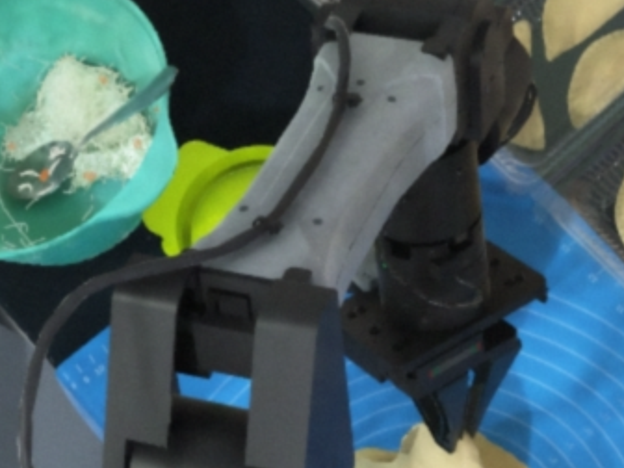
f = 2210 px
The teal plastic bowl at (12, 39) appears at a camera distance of 1.40 meters.
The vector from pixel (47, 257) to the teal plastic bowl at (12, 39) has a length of 0.16 meters.
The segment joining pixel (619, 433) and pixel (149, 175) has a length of 0.31 meters.
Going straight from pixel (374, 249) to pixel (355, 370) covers 0.20 meters.
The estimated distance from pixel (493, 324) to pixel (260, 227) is 0.29 meters.
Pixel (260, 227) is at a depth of 0.92 meters.
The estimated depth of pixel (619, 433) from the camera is 1.26 meters.
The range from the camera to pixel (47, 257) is 1.33 meters.
